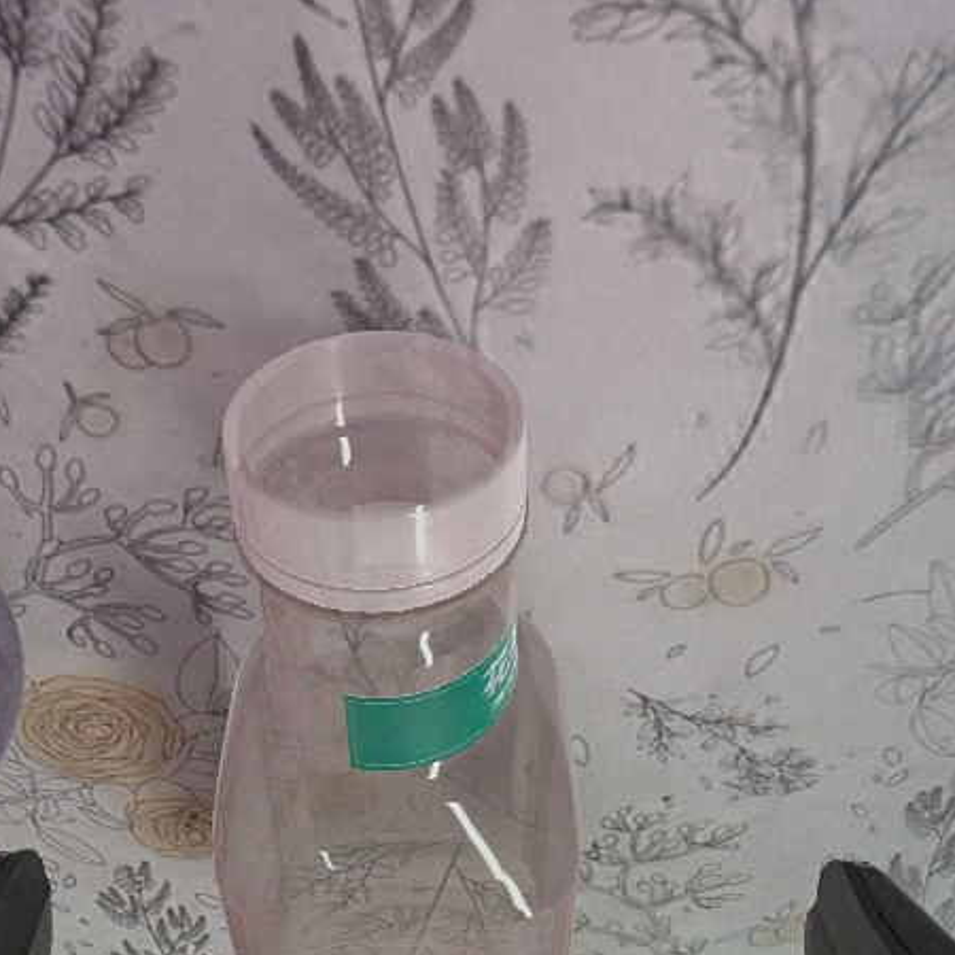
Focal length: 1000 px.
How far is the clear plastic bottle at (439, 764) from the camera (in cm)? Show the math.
Real size ≈ 5.6 cm
Edge pixels: (220, 764), (575, 764)
Apparent size = 575 - 220 = 355 px
Depth = focal length · real size / apparent size = 1000 · 5.6 / 355 = 15.8 cm
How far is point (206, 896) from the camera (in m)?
0.262
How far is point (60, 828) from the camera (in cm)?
24.5
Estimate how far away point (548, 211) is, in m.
0.146
